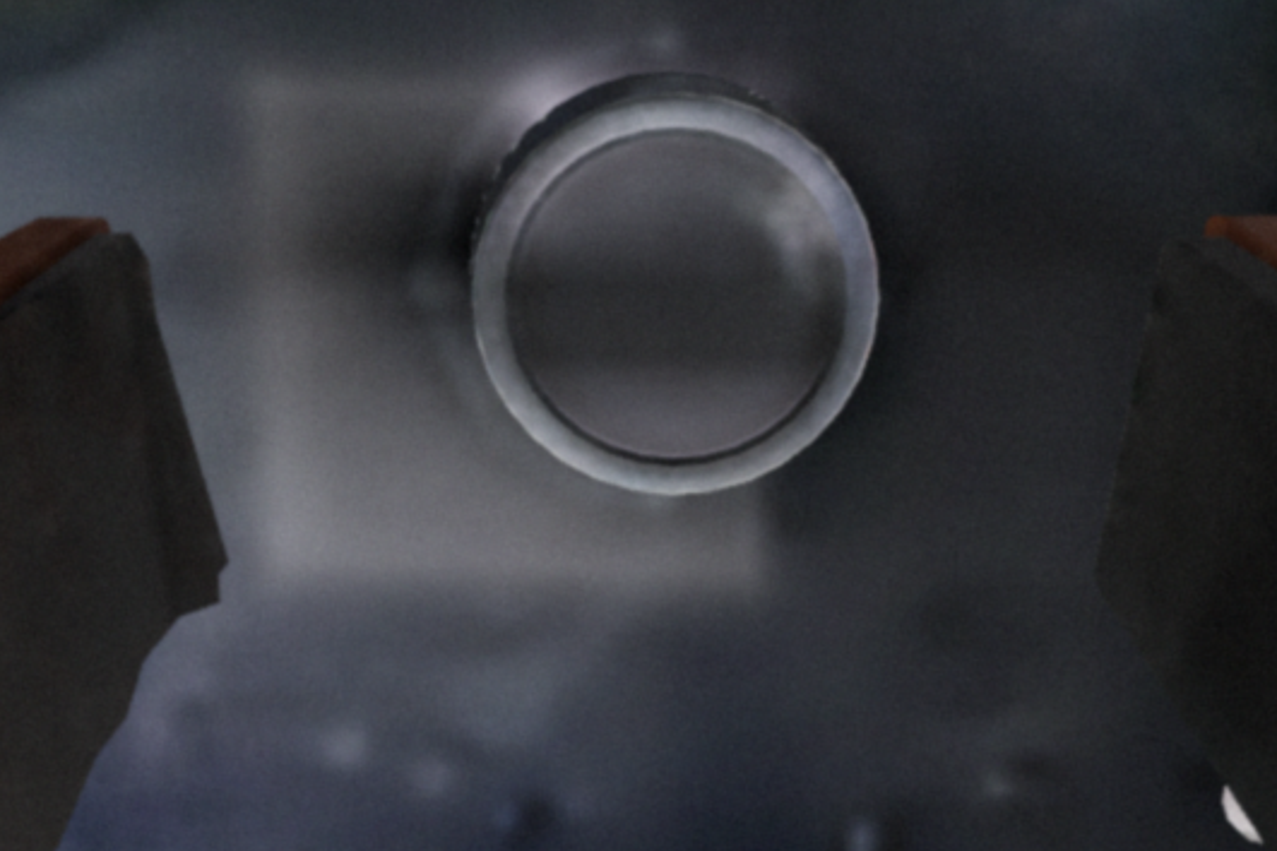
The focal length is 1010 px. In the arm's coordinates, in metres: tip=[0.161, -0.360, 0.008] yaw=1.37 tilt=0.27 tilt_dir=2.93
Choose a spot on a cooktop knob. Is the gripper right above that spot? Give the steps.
Cooktop knob: at (624, 275)
Going straight down, the gripper lands at: (641, 319)
Gap right in the picture ~ -0.001 m
Gap up in the picture ~ 0.005 m
Picture right, in the arm's axes = (cos(yaw), sin(yaw)) = (cos(1.37), sin(1.37)) = (0.199, 0.980)
Picture up, in the arm's axes = (-sin(yaw), cos(yaw)) = (-0.980, 0.199)
Move = gap right * picture right + gap up * picture up = -0.001 * (0.199, 0.980) + 0.005 * (-0.980, 0.199) = (-0.005, 0.000) m
Target = tip + move = (0.161, -0.360) + (-0.005, 0.000) = (0.156, -0.360) m
Length of the move = sqrt((-0.005)**2 + 0.000**2) = 0.005 m
Lined up (within 0.02 m)? 0.005 < 0.02, so yes
